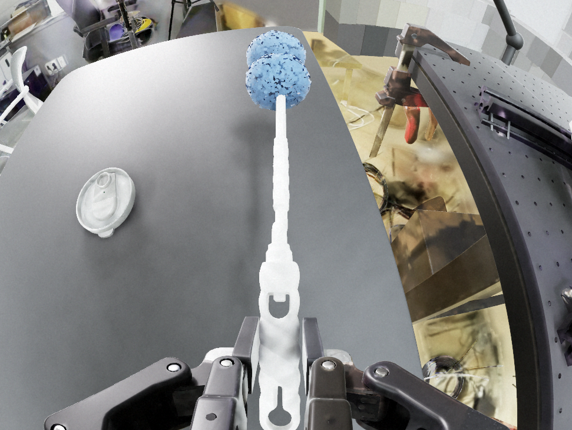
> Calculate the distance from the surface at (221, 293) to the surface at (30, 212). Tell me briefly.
roughly 34.7 cm
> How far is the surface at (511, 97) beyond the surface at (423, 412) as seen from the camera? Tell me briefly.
Roughly 20.6 cm farther from the camera.
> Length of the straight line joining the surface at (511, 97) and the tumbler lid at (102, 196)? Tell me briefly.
Looks like 56.8 cm.
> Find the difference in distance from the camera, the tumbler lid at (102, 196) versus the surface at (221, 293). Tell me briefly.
4.1 cm behind.
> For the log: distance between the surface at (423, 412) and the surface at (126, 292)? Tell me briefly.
Approximately 27.2 cm.
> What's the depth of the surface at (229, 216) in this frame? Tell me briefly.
Around 28.3 cm.
